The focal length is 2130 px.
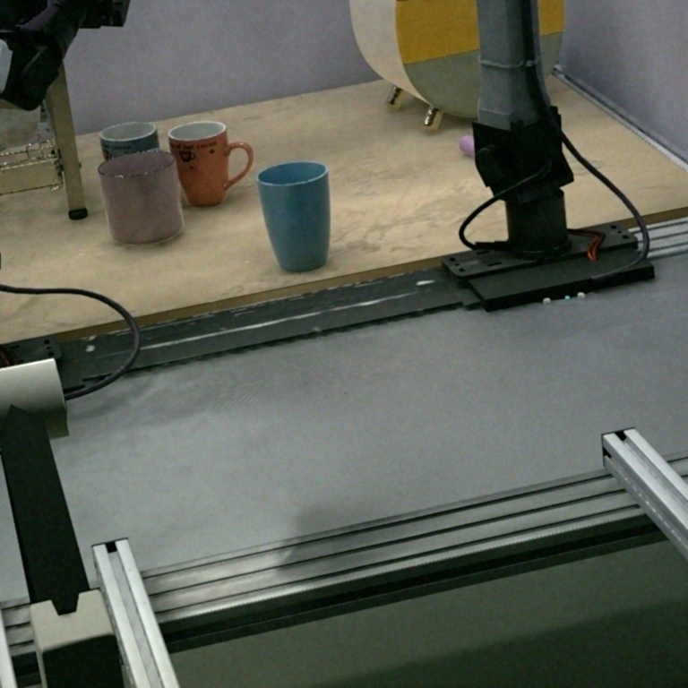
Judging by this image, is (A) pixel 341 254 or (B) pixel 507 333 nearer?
(B) pixel 507 333

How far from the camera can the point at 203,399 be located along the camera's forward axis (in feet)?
6.63

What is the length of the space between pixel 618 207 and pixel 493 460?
62.5 cm

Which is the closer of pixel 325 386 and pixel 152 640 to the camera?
pixel 152 640

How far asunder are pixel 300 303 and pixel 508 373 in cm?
29.7

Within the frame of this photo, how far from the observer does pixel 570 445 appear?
6.043 ft

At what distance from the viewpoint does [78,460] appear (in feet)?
6.33

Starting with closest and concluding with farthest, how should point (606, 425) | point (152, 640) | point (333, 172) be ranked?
point (152, 640)
point (606, 425)
point (333, 172)

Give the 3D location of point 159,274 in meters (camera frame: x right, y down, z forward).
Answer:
(-0.204, -0.076, 2.345)

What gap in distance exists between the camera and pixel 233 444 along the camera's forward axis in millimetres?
1921

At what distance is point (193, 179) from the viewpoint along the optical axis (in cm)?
251.5

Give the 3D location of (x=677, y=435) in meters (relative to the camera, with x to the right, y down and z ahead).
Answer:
(0.288, 0.079, 1.836)

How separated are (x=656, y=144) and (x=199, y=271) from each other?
62.2 centimetres

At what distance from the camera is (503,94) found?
2155 mm

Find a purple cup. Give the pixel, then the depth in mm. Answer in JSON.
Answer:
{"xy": [156, 190], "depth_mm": 2406}

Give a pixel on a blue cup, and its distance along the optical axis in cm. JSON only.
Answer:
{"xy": [307, 245], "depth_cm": 227.8}

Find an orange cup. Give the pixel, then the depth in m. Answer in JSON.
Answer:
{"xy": [198, 158], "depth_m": 2.499}

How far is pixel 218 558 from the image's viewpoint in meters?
1.72

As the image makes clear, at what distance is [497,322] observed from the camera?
2114 mm

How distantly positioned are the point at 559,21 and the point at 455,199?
1.226ft
